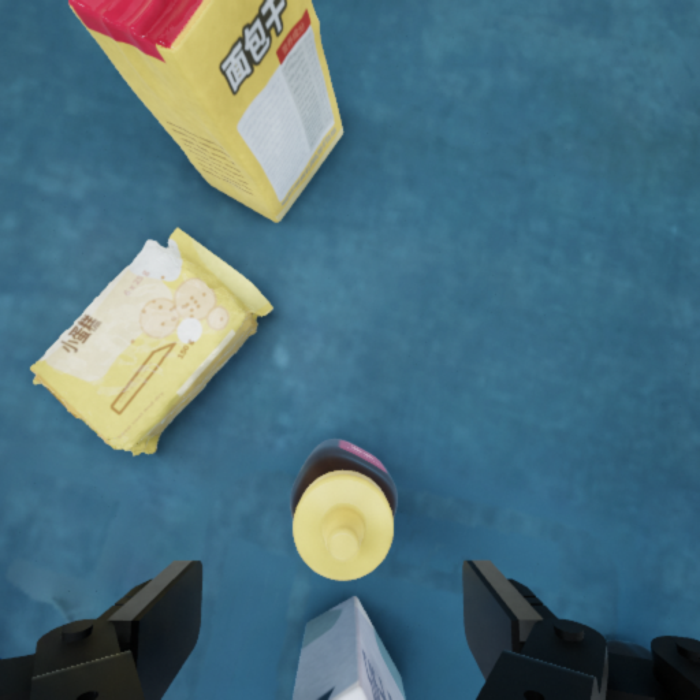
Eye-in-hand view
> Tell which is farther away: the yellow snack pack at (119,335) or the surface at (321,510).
The yellow snack pack at (119,335).
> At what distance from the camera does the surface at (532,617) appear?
Roughly 8.8 centimetres.
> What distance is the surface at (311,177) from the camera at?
Roughly 35.2 centimetres.
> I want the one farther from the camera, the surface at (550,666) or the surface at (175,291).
The surface at (175,291).
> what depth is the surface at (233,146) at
Roughly 25.8 centimetres.
